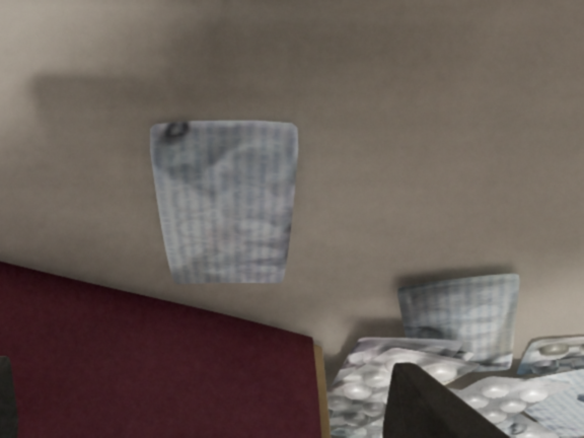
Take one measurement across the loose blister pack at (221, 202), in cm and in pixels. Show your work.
Actual size: about 3.3 cm
Edges: (157, 202), (293, 202)
Size in the image = 293 - 157 = 136 px
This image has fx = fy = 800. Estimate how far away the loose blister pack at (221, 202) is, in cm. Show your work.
Distance from the camera = focal length * actual size / size in the image = 800 * 3.3 / 136 = 19.4 cm
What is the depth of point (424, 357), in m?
0.257
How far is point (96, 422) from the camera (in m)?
0.219
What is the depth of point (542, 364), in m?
0.292
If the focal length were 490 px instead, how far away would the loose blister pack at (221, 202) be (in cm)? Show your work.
Distance from the camera = focal length * actual size / size in the image = 490 * 3.3 / 136 = 11.9 cm
